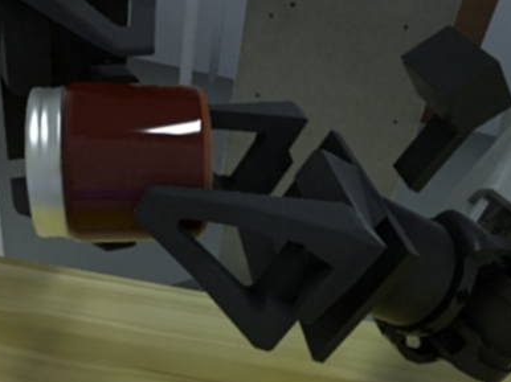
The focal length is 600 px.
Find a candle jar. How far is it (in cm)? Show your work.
Pixel: (158, 150)
Edge pixels: (137, 83), (137, 240)
Apparent size = 240 - 83 = 157 px
True size ≈ 5.9 cm
Depth = focal length × true size / apparent size = 600 × 5.9 / 157 = 22.5 cm
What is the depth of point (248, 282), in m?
0.712
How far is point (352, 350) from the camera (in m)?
0.623
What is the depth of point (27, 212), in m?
0.305
